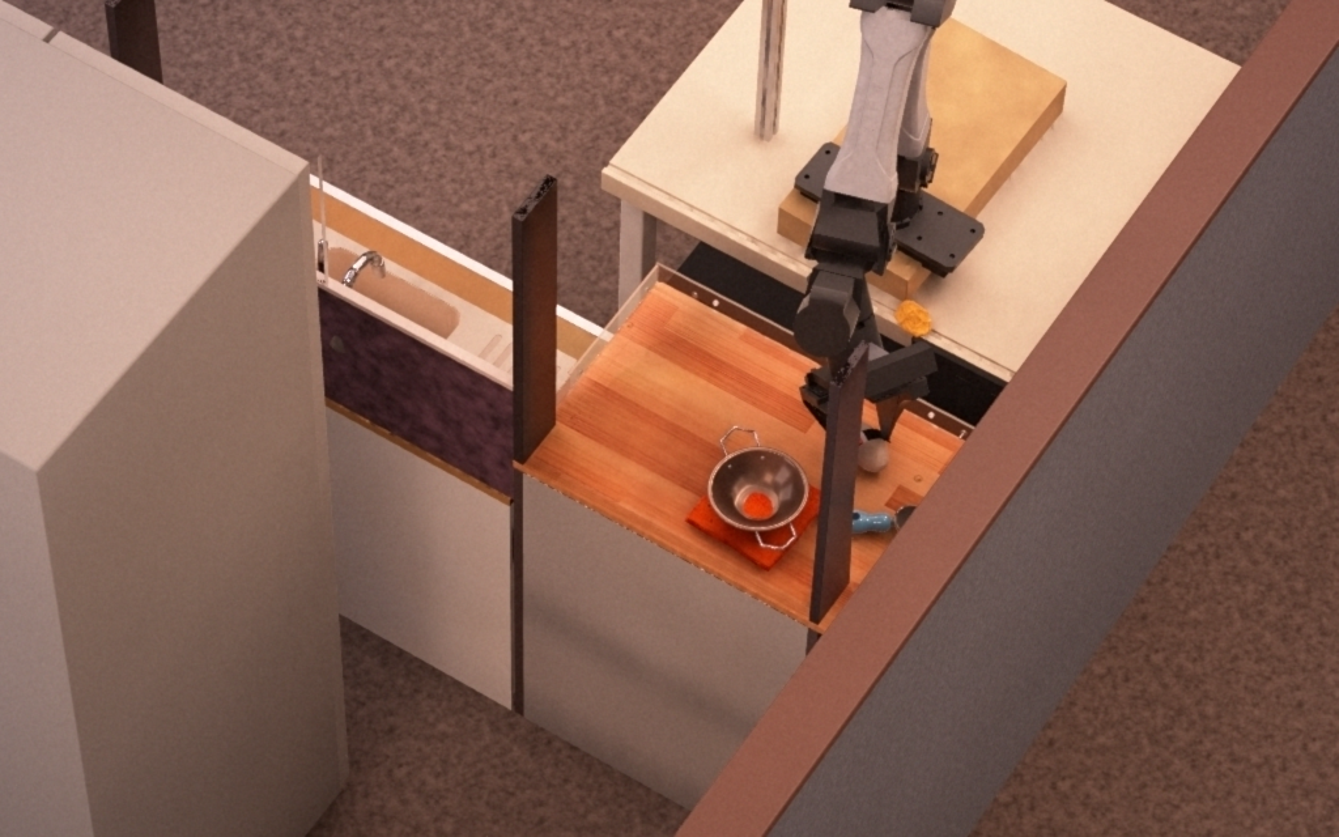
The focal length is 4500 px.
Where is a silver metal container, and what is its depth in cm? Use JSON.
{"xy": [753, 471], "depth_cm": 450.9}
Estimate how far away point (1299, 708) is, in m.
4.953
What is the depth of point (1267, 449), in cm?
515.5
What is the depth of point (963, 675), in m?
4.465
